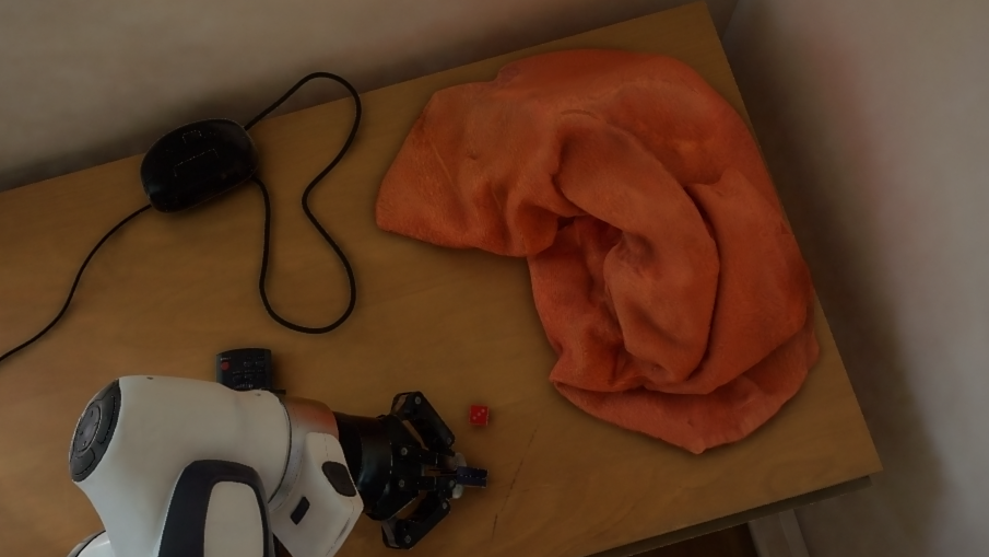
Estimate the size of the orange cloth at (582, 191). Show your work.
Actual size: about 40.9 cm
Endpoints: (465, 84), (799, 389)
Size in the image = sqrt((799 - 465)^2 + (389 - 84)^2) = 452 px
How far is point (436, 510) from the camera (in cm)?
87.6
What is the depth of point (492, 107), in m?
0.96
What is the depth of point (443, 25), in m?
1.03
